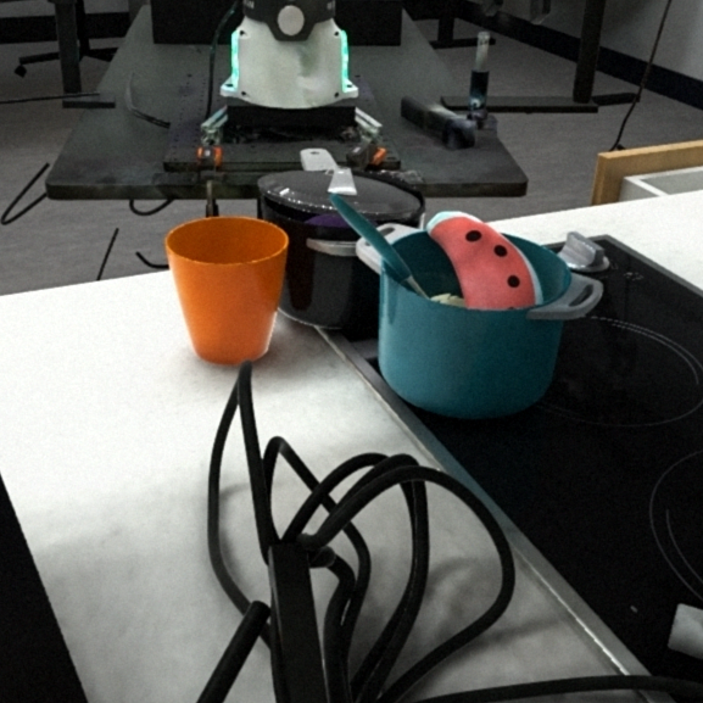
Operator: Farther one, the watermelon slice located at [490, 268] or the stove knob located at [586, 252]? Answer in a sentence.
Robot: The stove knob is further.
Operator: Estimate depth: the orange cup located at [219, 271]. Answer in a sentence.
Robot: I'd estimate 574 millimetres.
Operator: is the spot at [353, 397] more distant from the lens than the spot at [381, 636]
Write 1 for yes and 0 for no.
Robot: 1
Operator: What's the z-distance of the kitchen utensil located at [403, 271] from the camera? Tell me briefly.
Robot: About 556 millimetres.
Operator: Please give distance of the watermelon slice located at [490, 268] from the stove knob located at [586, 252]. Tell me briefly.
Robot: Somewhere around 211 millimetres.
